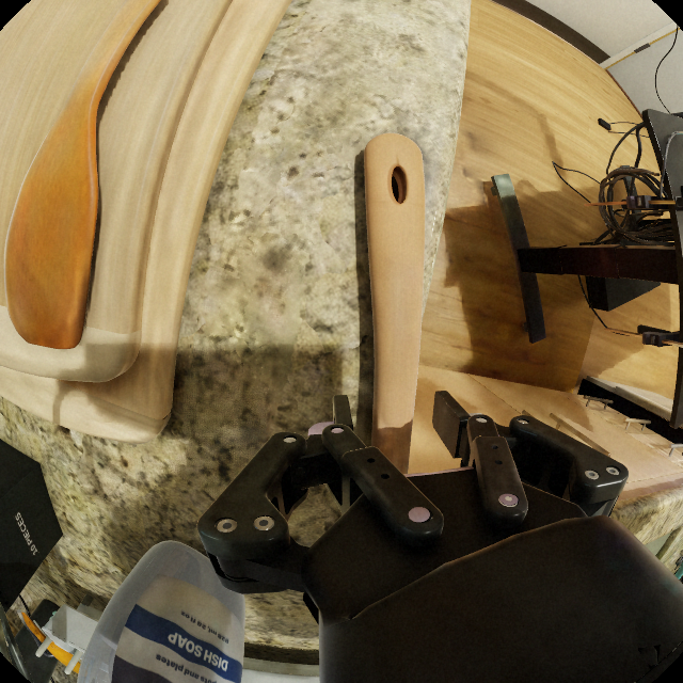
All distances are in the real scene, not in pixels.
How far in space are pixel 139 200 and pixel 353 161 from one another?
0.352ft

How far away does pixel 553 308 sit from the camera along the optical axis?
1059mm

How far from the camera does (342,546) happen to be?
2.58 inches

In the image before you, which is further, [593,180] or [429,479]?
[593,180]

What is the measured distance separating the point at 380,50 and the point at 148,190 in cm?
15.2

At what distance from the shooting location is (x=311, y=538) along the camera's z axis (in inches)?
7.67

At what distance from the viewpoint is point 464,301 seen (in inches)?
40.65

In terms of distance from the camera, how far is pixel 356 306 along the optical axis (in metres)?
0.163

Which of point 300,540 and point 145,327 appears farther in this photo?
point 300,540

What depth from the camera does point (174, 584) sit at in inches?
5.80

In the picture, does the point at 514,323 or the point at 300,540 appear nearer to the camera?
the point at 300,540

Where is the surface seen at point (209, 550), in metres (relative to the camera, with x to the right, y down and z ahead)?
(-0.034, 0.054, 0.065)

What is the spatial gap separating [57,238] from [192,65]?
108 mm

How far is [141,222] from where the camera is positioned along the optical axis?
118 millimetres

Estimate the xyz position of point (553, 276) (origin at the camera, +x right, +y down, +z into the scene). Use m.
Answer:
(0.825, -0.251, 1.032)

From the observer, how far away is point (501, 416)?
61.7 cm

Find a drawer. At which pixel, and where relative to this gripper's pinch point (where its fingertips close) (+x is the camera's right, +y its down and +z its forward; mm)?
(666, 446), offset (940, 276, 381)

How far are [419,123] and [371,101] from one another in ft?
0.095
